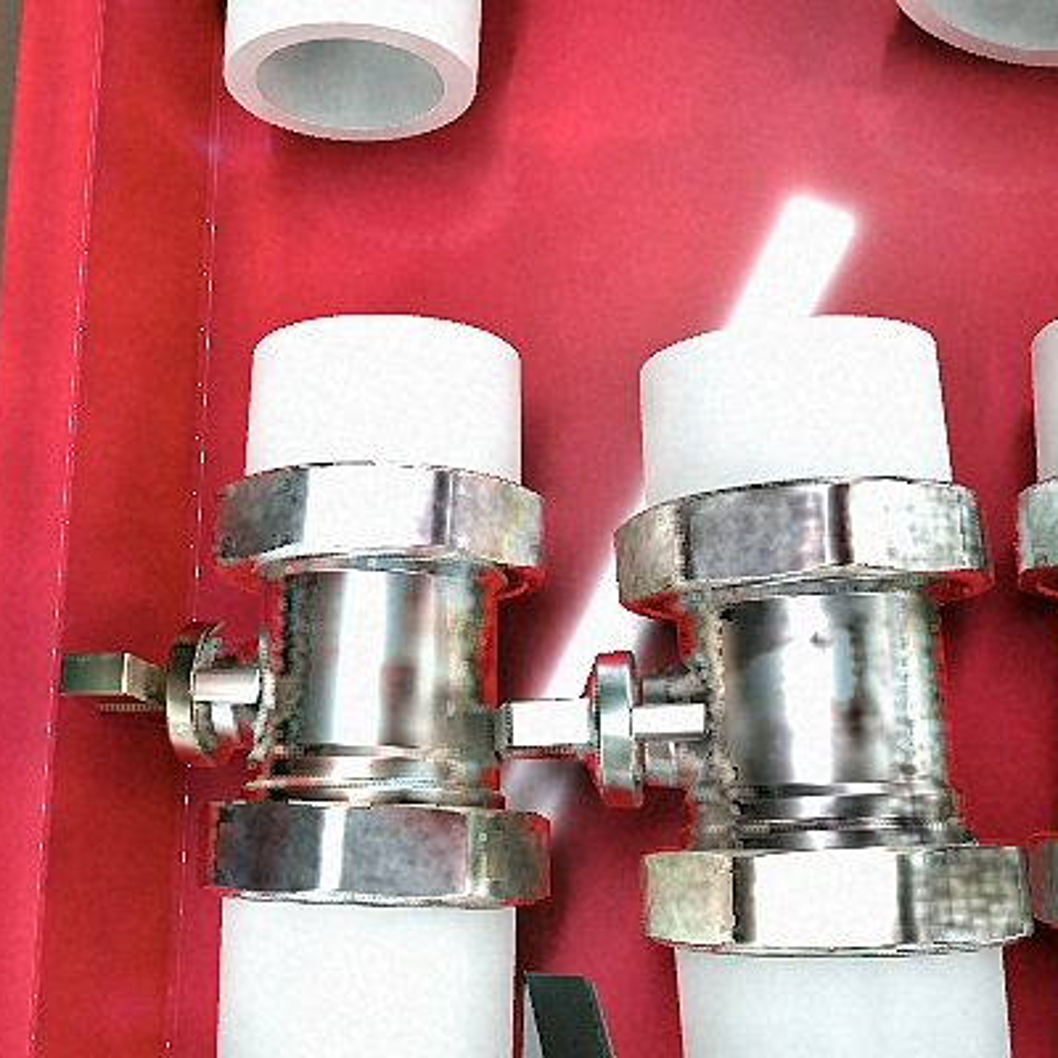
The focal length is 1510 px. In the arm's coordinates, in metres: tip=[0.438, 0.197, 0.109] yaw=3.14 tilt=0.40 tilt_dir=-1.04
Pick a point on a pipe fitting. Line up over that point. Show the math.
Pipe fitting: pixel (368, 707)
Going straight down, the gripper lands at: (330, 1012)
Error right in the image ≈ 0.004 m
Error up in the image ≈ 0.039 m
Image right, in the arm's axes = (cos(yaw), sin(yaw)) = (cos(3.14), sin(3.14)) = (-1.000, 0.002)
Image up, in the arm's axes = (-sin(yaw), cos(yaw)) = (-0.002, -1.000)
Move = error right × image right + error up × image up = 0.004 × (-1.000, 0.002) + 0.039 × (-0.002, -1.000) = (-0.004, -0.039) m
Goal = tip + move = (0.438, 0.197) + (-0.004, -0.039) = (0.434, 0.158) m
Distance to move = √((-0.004)² + (-0.039)²) = 0.039 m
Lined up already (within 0.02 m)? 0.039 ≥ 0.02, so no
